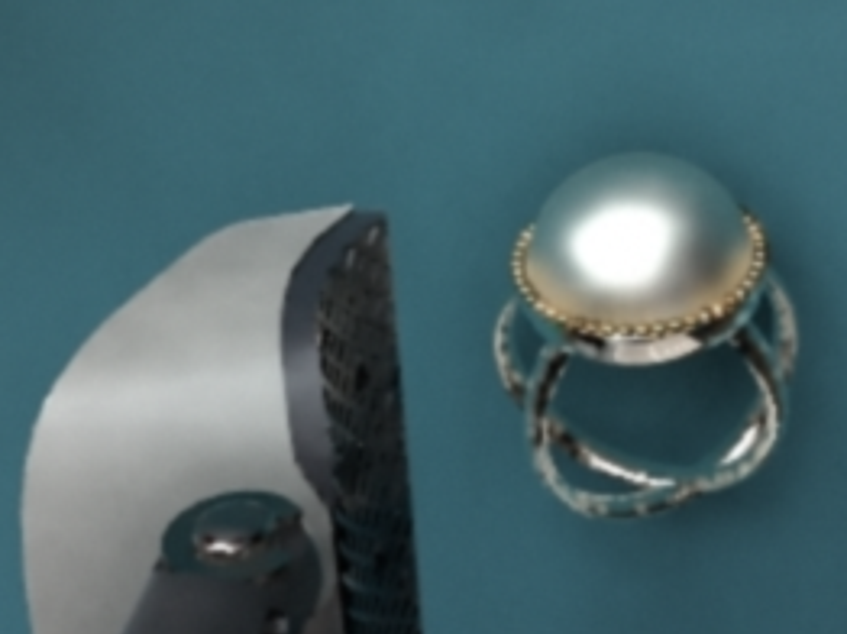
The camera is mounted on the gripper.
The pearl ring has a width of 33 millimeters.
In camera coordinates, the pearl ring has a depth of 152 millimeters.
